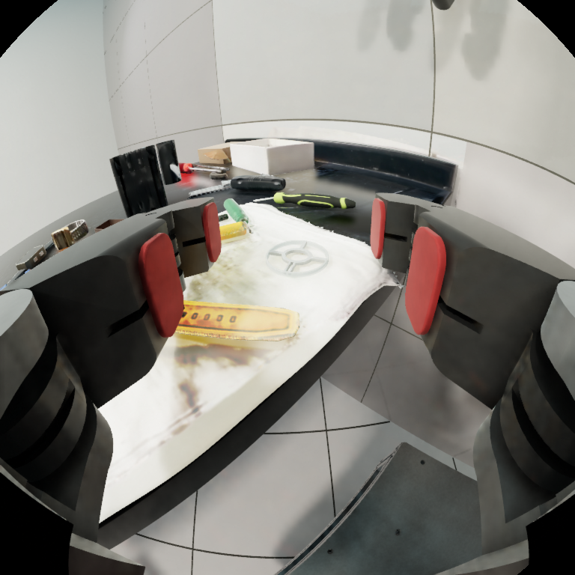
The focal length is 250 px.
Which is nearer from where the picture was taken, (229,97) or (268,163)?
(268,163)

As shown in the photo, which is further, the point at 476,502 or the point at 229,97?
the point at 229,97

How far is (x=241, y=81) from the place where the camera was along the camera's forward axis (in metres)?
0.508

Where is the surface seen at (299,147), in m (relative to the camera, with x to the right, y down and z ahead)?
(0.020, -0.236, 0.385)

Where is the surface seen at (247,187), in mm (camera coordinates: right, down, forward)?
(-53, -133, 316)

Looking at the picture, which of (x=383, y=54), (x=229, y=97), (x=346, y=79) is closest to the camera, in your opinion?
(x=383, y=54)

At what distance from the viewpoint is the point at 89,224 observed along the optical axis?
0.305 metres

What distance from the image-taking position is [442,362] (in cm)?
6.5

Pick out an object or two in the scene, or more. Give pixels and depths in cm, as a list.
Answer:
- gold wristwatch (266,321): 12.5 cm
- gold watch (59,239): 23.8 cm
- white box (250,156): 40.6 cm
- yellow screwdriver (228,229): 19.9 cm
- spoked spacer ring (295,262): 16.6 cm
- black tool stand (123,177): 25.1 cm

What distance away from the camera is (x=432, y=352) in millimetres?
68

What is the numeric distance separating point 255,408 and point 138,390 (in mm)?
56

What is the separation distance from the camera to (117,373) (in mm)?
61

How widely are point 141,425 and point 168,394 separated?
0.063 ft

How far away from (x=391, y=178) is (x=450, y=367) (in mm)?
395

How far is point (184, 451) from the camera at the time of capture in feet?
0.256

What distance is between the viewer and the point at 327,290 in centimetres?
14.9

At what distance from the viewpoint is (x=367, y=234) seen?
0.211 m

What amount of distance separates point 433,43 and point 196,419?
1.738 ft
